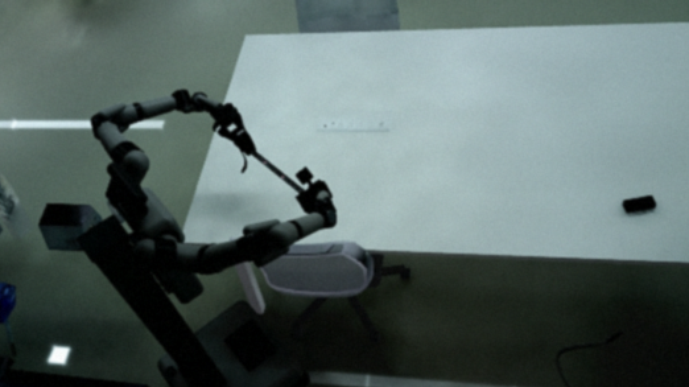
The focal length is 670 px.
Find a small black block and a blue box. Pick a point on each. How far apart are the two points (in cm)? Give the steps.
Small black block: pixel (650, 201), depth ≈ 227.4 cm
Blue box: pixel (1, 305), depth ≈ 245.8 cm
Difference across the image ≈ 233.1 cm
Depth difference = 245.8 − 227.4 = 18.4 cm
Straight-line distance = √(difference across the image² + depth difference²) = √(233.1² + 18.4²) = 233.8 cm
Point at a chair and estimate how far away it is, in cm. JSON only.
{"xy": [318, 279], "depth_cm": 250.3}
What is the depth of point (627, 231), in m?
2.250
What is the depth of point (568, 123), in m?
2.559
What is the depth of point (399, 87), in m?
2.811
